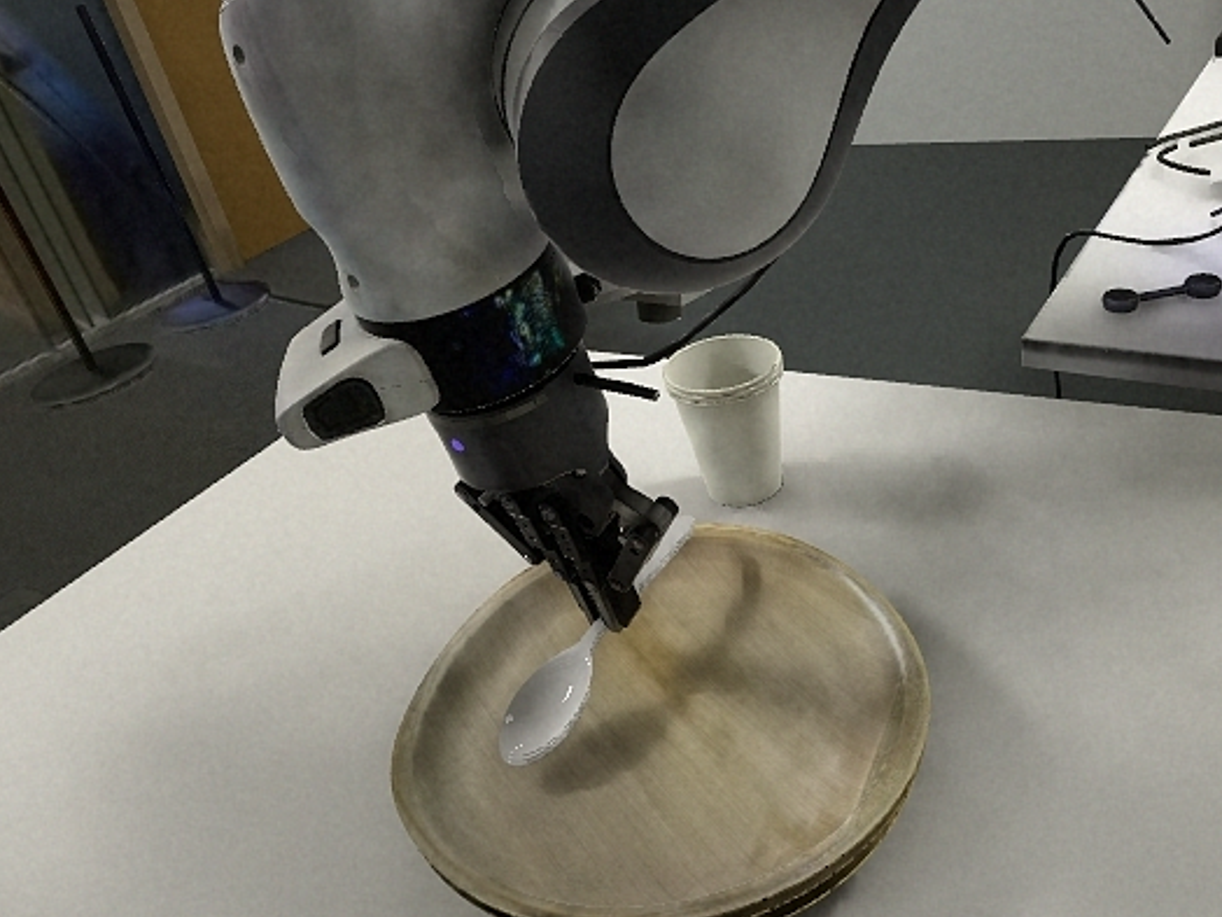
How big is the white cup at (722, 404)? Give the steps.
Physical span ~ 11.6 cm
Opposite edges: (722, 336), (722, 506)
Span in pixels = 506 - 336 = 170 px
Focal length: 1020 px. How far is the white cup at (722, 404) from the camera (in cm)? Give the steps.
Depth = focal length * physical span / span in pixels = 1020 * 11.6 / 170 = 69.6 cm
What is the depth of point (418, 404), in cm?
40.1
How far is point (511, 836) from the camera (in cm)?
45.8
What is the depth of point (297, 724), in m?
0.587
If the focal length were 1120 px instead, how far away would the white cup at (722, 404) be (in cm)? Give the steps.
Depth = focal length * physical span / span in pixels = 1120 * 11.6 / 170 = 76.4 cm
